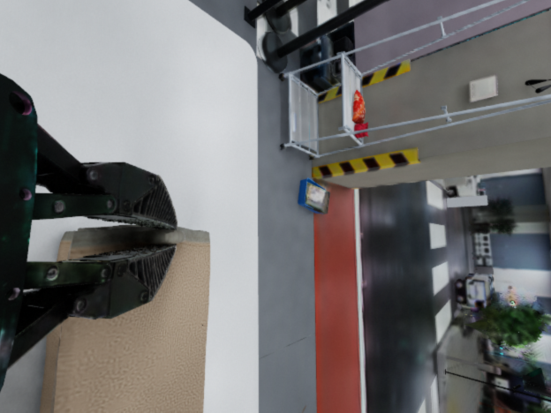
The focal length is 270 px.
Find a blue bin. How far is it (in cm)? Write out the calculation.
Position in the image: (315, 200)
Opposite edges: (312, 211), (315, 182)
Span in pixels = √((315 - 312)² + (211 - 182)²) = 29 px
True span ≈ 23.2 cm
Distance from the camera = focal length · true span / span in pixels = 270 · 23.2 / 29 = 216.0 cm
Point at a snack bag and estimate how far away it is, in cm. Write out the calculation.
Position in the image: (358, 113)
Opposite edges: (358, 123), (360, 92)
Span in pixels = √((360 - 358)² + (123 - 92)²) = 31 px
True span ≈ 21.1 cm
Distance from the camera = focal length · true span / span in pixels = 270 · 21.1 / 31 = 183.8 cm
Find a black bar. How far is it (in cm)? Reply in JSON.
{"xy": [294, 44], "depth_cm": 185.9}
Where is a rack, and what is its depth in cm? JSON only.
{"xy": [301, 123], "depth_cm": 205.3}
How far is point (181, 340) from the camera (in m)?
0.22
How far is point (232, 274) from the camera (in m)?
0.50
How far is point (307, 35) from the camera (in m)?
1.79
